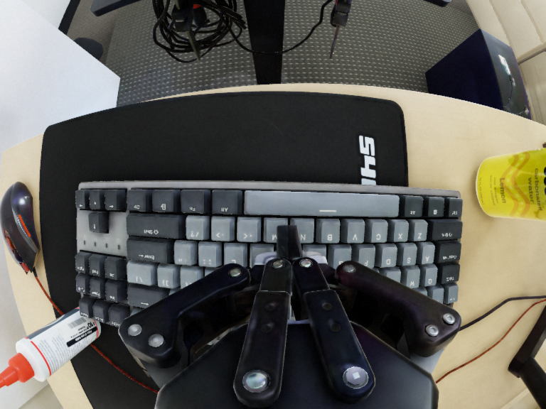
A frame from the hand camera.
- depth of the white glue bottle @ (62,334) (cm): 13.7
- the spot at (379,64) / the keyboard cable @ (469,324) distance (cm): 114.0
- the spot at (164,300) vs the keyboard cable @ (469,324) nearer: spot at (164,300)
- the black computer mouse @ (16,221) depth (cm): 16.5
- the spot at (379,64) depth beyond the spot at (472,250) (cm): 74.2
